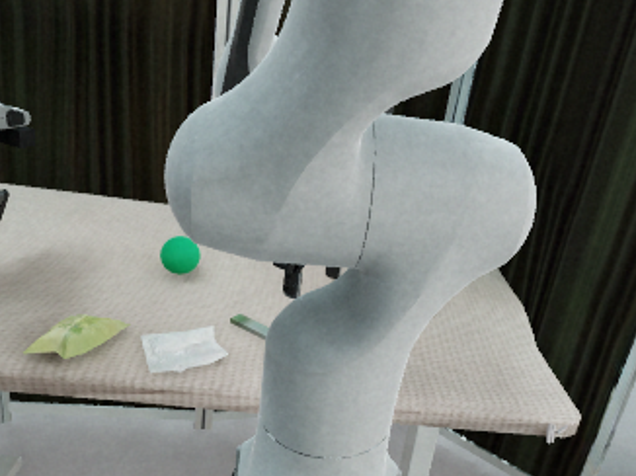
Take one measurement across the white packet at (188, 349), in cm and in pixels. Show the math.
True size ≈ 9.5 cm
Edge pixels: (146, 355), (220, 345)
Apparent size = √((220 − 146)² + (355 − 345)²) = 75 px
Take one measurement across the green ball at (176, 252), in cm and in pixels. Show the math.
True size ≈ 6.1 cm
Edge pixels: (167, 242), (193, 269)
Apparent size = √((193 − 167)² + (269 − 242)²) = 37 px
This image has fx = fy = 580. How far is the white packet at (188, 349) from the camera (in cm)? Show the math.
Depth = focal length × true size / apparent size = 580 × 9.5 / 75 = 73.5 cm
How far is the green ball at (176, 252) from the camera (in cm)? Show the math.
Depth = focal length × true size / apparent size = 580 × 6.1 / 37 = 95.6 cm
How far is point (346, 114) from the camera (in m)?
0.307
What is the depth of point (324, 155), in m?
0.323
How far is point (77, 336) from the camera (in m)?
0.733
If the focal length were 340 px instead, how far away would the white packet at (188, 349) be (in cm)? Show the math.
Depth = focal length × true size / apparent size = 340 × 9.5 / 75 = 43.1 cm
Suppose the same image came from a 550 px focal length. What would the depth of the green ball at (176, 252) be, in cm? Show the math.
Depth = focal length × true size / apparent size = 550 × 6.1 / 37 = 90.7 cm
